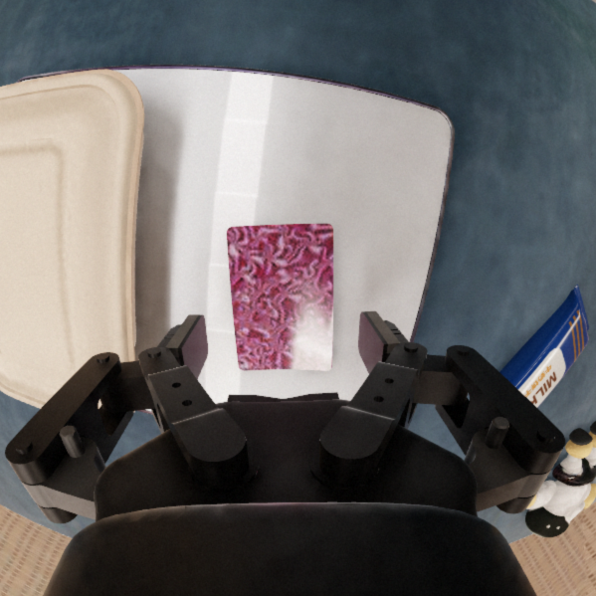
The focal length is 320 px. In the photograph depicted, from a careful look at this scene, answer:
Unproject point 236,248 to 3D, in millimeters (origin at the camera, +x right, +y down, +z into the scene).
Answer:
(-33, -26, 170)

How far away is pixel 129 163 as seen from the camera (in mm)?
115

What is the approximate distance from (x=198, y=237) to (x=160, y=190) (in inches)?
1.35

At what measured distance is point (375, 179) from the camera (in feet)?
0.533

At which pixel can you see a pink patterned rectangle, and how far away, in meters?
[298, 277], 0.177 meters

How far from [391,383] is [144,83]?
0.189 m

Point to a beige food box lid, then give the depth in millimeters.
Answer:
(23,306), 133 millimeters

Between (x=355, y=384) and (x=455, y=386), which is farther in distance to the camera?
(x=355, y=384)

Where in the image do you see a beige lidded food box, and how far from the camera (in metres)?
[139, 103], 0.108 metres

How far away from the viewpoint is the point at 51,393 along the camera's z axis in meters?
0.150

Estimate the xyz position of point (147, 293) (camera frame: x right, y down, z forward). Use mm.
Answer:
(-89, -2, 179)

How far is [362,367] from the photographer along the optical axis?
0.656ft

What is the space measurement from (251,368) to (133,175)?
12.8cm

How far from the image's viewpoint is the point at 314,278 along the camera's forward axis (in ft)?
0.582

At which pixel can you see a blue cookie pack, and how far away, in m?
(566, 341), 0.187 m

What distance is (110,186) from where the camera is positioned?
11.7cm

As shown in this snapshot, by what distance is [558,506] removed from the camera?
254 mm

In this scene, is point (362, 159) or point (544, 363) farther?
point (544, 363)

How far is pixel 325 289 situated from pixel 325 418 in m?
0.107

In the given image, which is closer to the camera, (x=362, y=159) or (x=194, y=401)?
(x=194, y=401)

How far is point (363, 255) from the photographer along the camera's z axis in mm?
176
